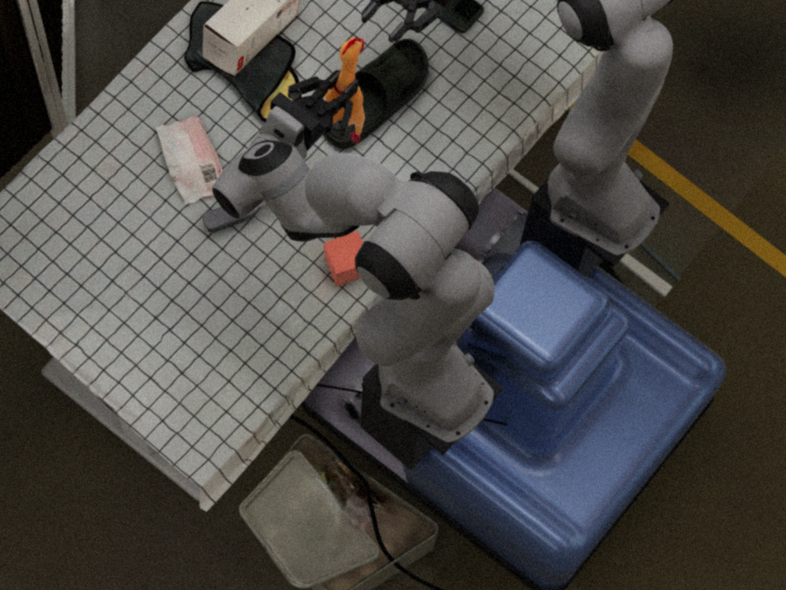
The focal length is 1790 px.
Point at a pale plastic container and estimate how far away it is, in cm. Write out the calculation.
Pixel: (292, 540)
Edge pixels: (263, 478), (341, 574)
Size in the image = √((341 − 263)² + (574 − 478)²) = 124 px
Actual size ≈ 27.0 cm
Distance = focal length × actual size / size in the image = 1790 × 27.0 / 124 = 389.8 cm
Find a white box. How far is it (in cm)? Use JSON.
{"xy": [276, 4], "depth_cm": 350.6}
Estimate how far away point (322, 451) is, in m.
3.937
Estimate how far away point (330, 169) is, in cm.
277.4
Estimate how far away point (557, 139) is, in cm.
312.7
